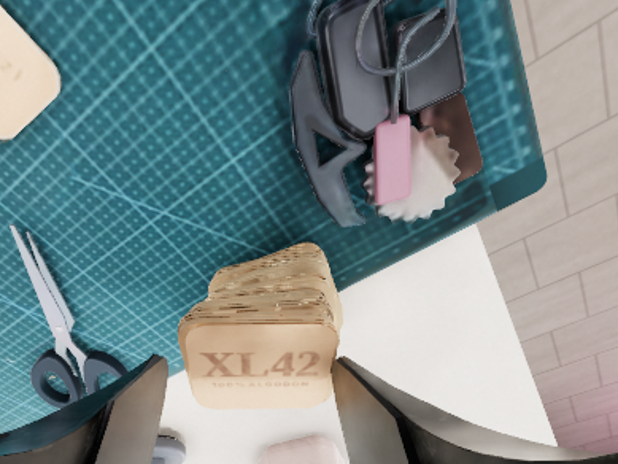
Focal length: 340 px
Say the depth of the keychain at <409, 156>. Report lengths in centimeters. Number only.
15.0
What is the direct line distance between the keychain at <409, 156> and the black handled scissors at <48, 359>? Report lengths in centimeters. Number only.
22.4
Please report the distance between the lens and the black handled scissors at <48, 359>. Report lengths in centimeters. Number only.
17.5
quick q: the spot at <161, 194> under 30 centimeters from the cam? Return a boolean.
true
